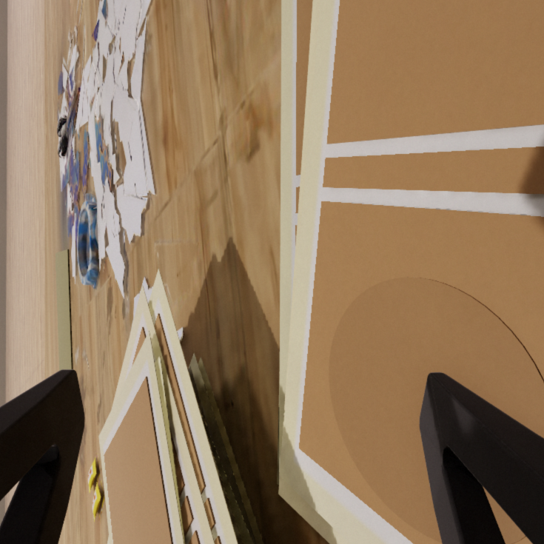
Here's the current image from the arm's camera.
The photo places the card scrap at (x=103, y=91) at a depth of 64.5 cm.
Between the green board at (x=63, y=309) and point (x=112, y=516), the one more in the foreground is point (x=112, y=516).
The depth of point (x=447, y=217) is 16.6 cm.
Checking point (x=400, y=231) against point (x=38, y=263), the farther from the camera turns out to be point (x=38, y=263).
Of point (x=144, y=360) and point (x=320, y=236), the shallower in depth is point (x=320, y=236).
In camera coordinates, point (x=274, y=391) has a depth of 28.1 cm.
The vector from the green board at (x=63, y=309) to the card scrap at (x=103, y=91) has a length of 40.0 cm.
